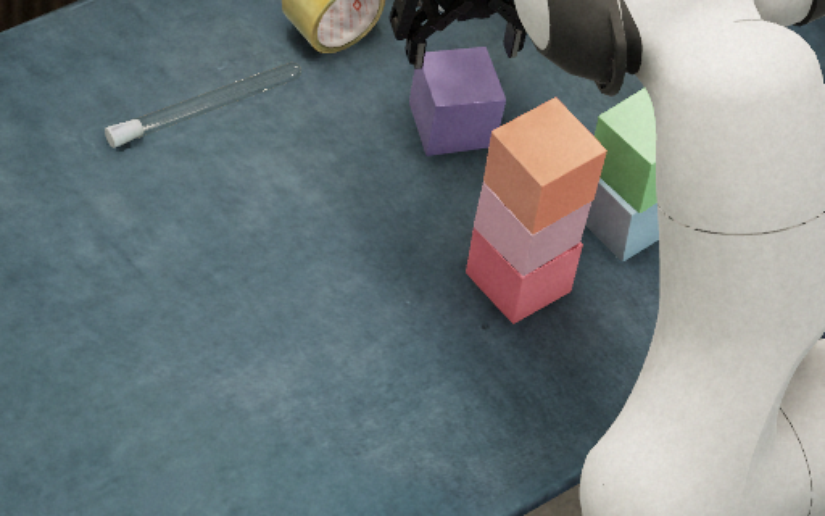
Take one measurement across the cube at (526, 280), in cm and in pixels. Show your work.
Actual span ~ 9.8 cm
Edges: (465, 271), (571, 287)
Span in pixels = sqrt((571 - 465)**2 + (287 - 271)**2) = 107 px
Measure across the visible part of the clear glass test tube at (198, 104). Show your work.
Actual span ~ 17.4 cm
Edges: (138, 127), (300, 67)
Span in pixels = sqrt((300 - 138)**2 + (127 - 67)**2) = 173 px
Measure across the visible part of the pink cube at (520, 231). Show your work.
Actual span ~ 9.6 cm
Edges: (473, 223), (580, 242)
Span in pixels = sqrt((580 - 473)**2 + (242 - 223)**2) = 109 px
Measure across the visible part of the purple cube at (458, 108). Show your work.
Actual span ~ 9.8 cm
Edges: (450, 50), (464, 151)
Span in pixels = sqrt((464 - 450)**2 + (151 - 50)**2) = 102 px
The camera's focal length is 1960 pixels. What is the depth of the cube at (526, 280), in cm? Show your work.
Distance from the camera = focal length * actual span / span in pixels = 1960 * 9.8 / 107 = 179.5 cm
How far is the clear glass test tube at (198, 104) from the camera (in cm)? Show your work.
Distance from the camera = focal length * actual span / span in pixels = 1960 * 17.4 / 173 = 197.1 cm
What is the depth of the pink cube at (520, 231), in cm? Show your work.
Distance from the camera = focal length * actual span / span in pixels = 1960 * 9.6 / 109 = 172.6 cm
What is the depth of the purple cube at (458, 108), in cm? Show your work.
Distance from the camera = focal length * actual span / span in pixels = 1960 * 9.8 / 102 = 188.3 cm
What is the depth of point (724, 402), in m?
1.208
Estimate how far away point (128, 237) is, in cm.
178.7
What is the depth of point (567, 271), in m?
1.772
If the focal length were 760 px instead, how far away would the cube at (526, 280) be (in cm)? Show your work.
Distance from the camera = focal length * actual span / span in pixels = 760 * 9.8 / 107 = 69.6 cm
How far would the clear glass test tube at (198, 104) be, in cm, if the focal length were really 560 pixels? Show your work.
Distance from the camera = focal length * actual span / span in pixels = 560 * 17.4 / 173 = 56.3 cm
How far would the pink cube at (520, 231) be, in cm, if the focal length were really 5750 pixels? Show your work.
Distance from the camera = focal length * actual span / span in pixels = 5750 * 9.6 / 109 = 506.4 cm
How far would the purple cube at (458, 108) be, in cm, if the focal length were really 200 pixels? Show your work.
Distance from the camera = focal length * actual span / span in pixels = 200 * 9.8 / 102 = 19.2 cm
